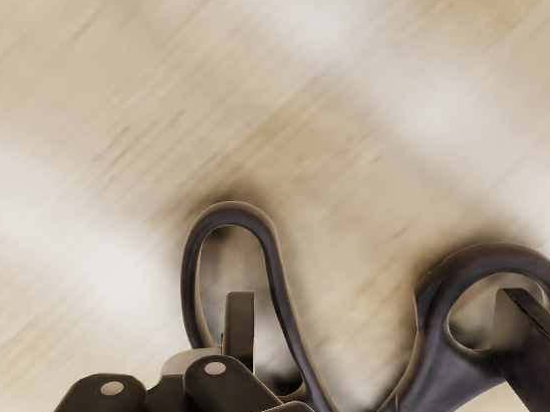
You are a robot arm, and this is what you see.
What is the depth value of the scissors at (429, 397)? 167mm
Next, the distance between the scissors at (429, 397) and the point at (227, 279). 64mm
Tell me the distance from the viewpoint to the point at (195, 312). 156mm
